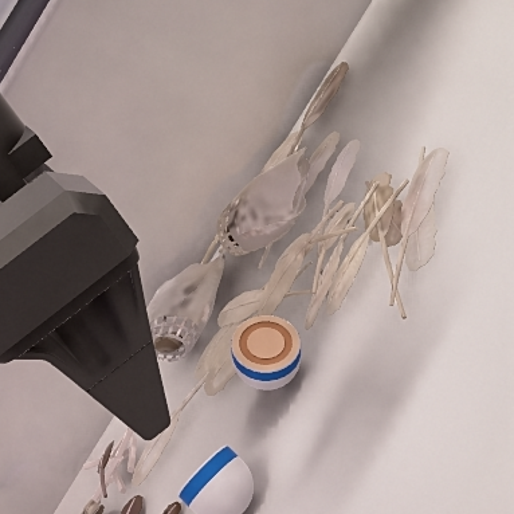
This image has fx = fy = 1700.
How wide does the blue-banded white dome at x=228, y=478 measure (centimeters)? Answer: 2.6
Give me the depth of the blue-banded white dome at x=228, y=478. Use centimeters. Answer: 62.9
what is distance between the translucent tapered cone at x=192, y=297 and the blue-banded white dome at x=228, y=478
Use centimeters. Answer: 12.8
